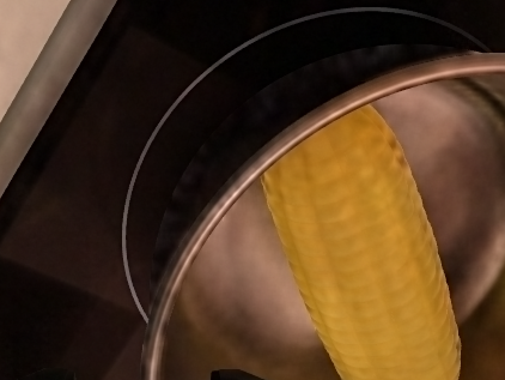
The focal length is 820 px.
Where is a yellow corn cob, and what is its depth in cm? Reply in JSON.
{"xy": [353, 164], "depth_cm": 16.1}
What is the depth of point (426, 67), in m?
0.135
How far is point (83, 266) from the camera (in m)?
0.197
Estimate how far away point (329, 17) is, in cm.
18.2
